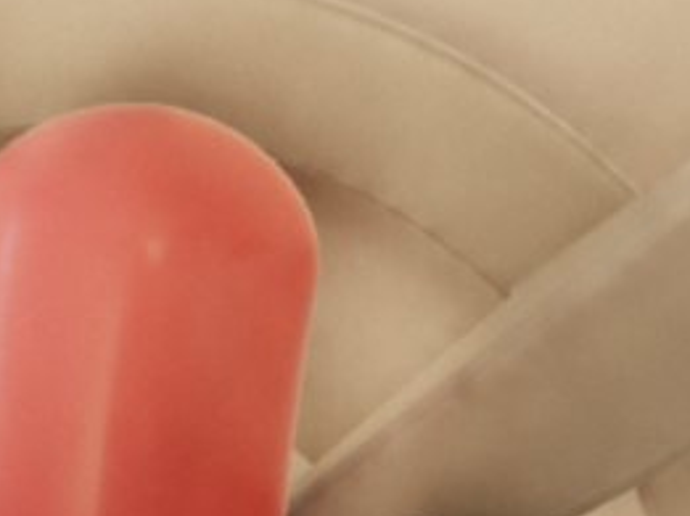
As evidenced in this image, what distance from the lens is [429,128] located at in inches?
5.12

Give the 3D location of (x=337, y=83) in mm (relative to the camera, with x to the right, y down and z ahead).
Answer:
(-1, -14, 130)

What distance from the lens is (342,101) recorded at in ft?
0.426

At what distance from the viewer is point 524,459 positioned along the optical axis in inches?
4.75

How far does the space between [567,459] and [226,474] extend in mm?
28

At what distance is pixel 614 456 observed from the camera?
0.393ft

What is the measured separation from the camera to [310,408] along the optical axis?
14.3cm

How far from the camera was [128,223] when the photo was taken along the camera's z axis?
0.101m

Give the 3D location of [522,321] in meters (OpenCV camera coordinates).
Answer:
(0.013, 0.005, 0.119)

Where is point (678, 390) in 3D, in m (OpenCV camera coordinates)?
(0.024, 0.010, 0.119)

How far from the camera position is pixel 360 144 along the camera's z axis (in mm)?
131

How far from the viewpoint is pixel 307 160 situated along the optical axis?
0.131 m

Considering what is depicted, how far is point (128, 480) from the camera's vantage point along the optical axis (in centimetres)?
10.3
